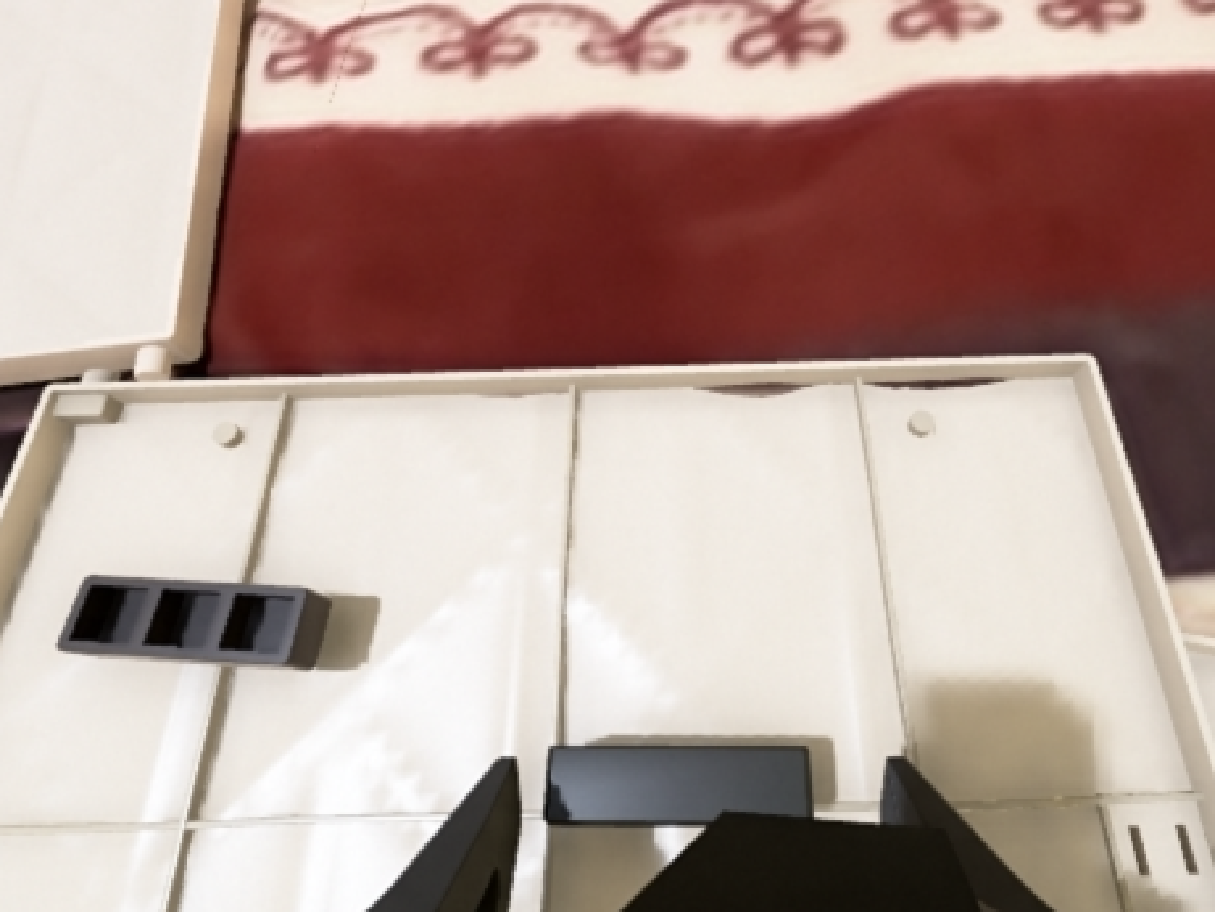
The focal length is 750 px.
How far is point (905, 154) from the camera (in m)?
0.21
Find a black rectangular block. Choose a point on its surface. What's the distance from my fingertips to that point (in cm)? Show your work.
Where the fingertips would meet: pixel (701, 784), depth ≈ 12.3 cm
Black rectangular block: pixel (683, 773), depth ≈ 12.3 cm
Forward = object depth − fingertip depth = 12.3 − 12.3 = 0.0 cm
Right of the fingertips ≈ -0.3 cm
Down from the fingertips ≈ -0.2 cm
Distance = √(forward² + right² + down²) = √(0.0² + (-0.3)² + (-0.2)²) = 0.4 cm
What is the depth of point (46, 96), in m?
0.20
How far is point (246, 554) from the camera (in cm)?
16.1
